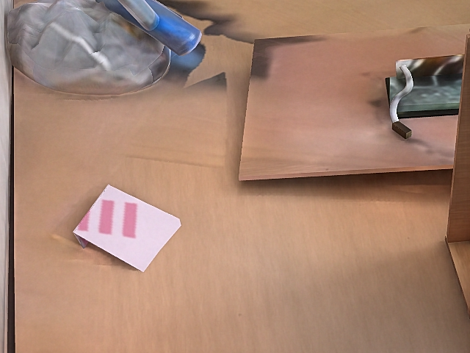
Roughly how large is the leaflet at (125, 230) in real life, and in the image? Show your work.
Physical span ≈ 8.9 cm
Opposite edges: (87, 212), (161, 248)
Apparent span = √((161 - 87)² + (248 - 212)²) = 82 px
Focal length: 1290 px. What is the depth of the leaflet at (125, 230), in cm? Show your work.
Distance from the camera = focal length · physical span / apparent span = 1290 · 8.9 / 82 = 140.0 cm
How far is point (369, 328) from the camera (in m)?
1.25
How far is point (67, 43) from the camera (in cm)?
156.6
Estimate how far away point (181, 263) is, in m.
1.33
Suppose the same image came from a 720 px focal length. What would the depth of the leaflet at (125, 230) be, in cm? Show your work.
Distance from the camera = focal length · physical span / apparent span = 720 · 8.9 / 82 = 78.1 cm
